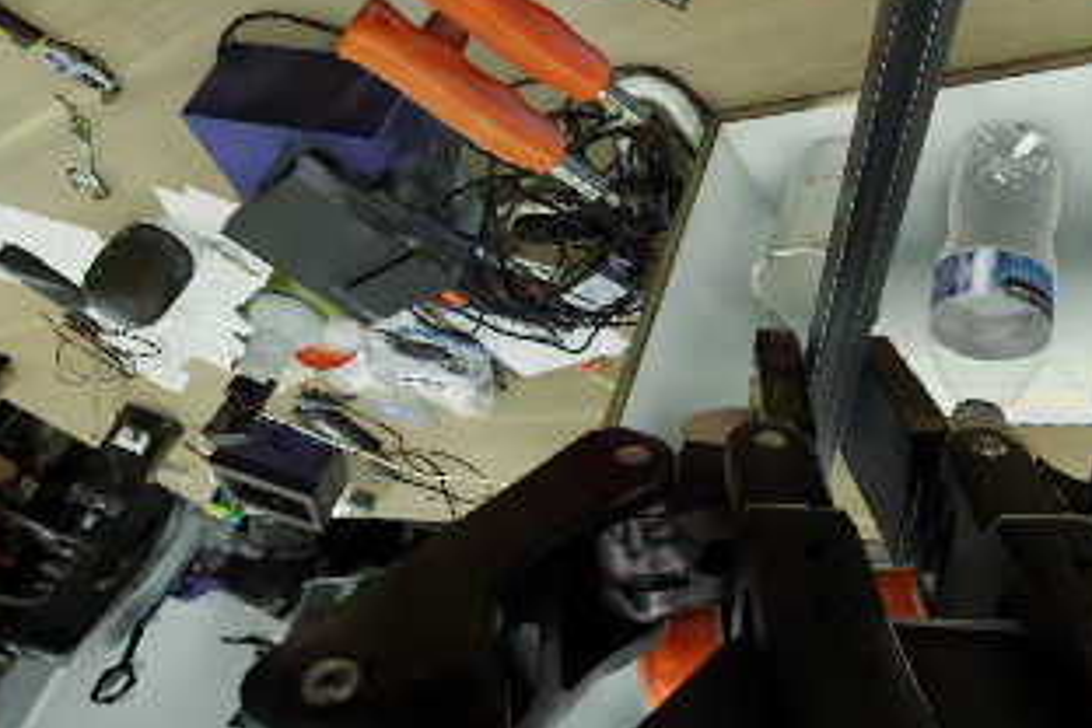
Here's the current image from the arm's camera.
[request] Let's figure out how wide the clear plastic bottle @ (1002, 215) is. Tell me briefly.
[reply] Looks like 0.063 metres.
